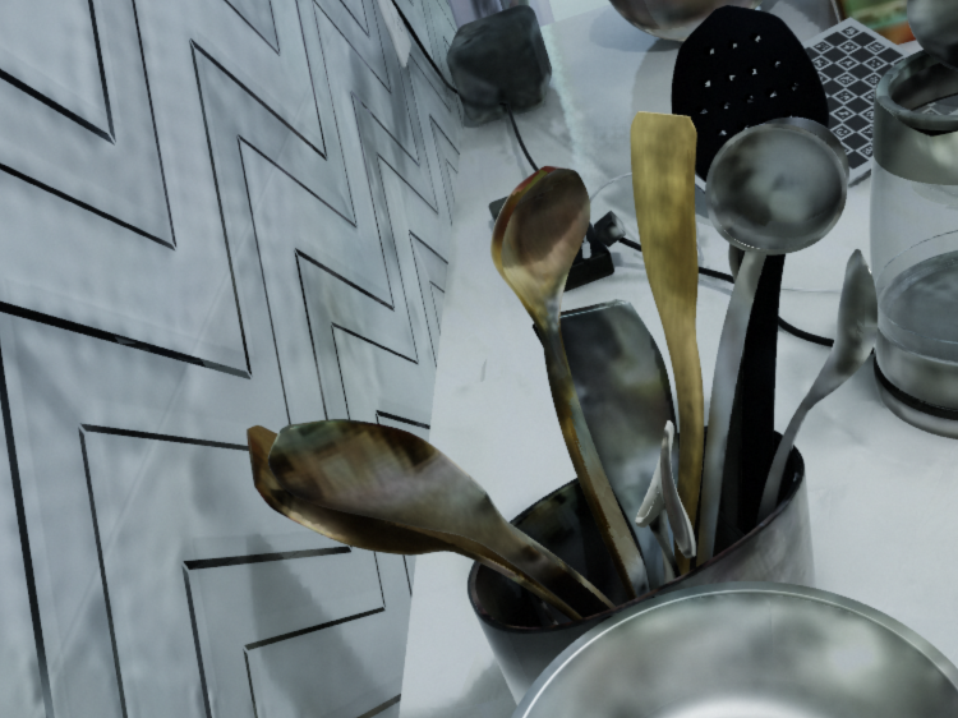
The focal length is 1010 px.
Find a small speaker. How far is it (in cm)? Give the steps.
Location: (514, 33)
Opposite edges: (484, 17), (516, 114)
Apparent span = √((516 − 484)² + (114 − 17)²) = 102 px
Real span ≈ 14.2 cm
Distance from the camera = focal length × real span / apparent span = 1010 × 14.2 / 102 = 140.6 cm
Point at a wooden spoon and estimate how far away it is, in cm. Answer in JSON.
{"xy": [443, 491], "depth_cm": 47.5}
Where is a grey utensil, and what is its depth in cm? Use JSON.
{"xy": [653, 511], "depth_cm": 54.6}
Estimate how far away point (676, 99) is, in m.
0.591
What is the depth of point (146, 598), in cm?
43.1
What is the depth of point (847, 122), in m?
1.044
